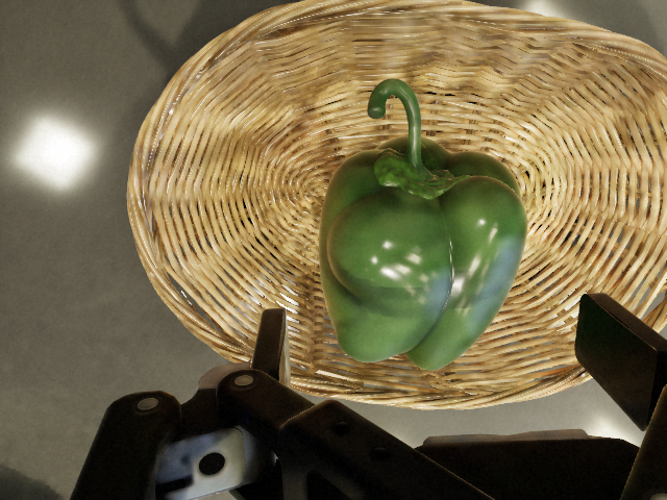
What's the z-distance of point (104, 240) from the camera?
about 264 mm
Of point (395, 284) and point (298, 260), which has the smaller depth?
point (395, 284)
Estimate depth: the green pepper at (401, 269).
about 180 mm
